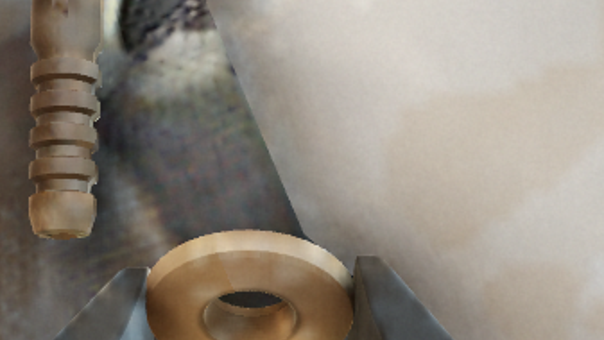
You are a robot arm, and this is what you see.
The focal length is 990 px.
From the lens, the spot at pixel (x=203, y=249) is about 0.104 m away.
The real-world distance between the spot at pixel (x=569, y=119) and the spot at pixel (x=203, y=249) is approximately 0.064 m.
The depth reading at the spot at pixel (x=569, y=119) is 0.142 m.
